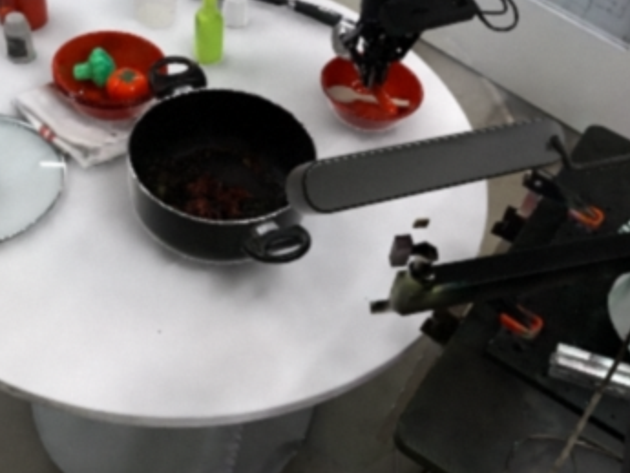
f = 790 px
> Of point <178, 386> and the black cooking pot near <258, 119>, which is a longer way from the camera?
The black cooking pot near <258, 119>.
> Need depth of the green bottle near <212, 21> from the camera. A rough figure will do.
122 cm.
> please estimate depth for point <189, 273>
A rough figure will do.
101 cm.
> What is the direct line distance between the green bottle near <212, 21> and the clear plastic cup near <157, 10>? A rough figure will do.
13 cm.
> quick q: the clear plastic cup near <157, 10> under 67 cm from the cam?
No.
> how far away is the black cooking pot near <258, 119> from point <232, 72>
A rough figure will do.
20 cm.
